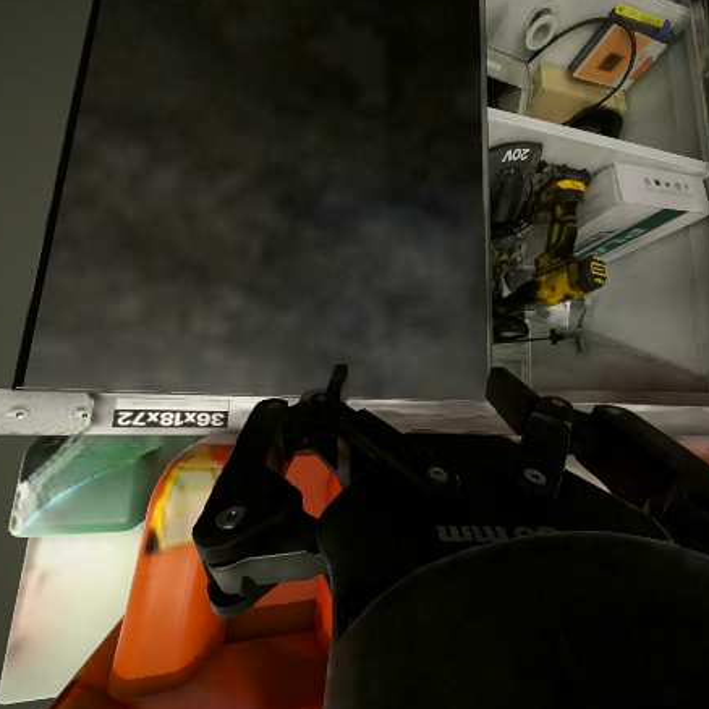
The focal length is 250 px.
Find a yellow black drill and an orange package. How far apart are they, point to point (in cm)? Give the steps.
Yellow black drill: pixel (560, 285), depth ~ 41.0 cm
Orange package: pixel (602, 60), depth ~ 50.3 cm
Gap in the image plane ~ 50.0 cm
Depth gap = 50.3 - 41.0 = 9.3 cm
Distance = sqrt(gap in the image plane**2 + depth gap**2) = sqrt(50.0**2 + 9.3**2) = 50.9 cm
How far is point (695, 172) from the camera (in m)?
0.431
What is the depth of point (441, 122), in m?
0.292
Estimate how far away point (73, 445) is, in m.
0.214
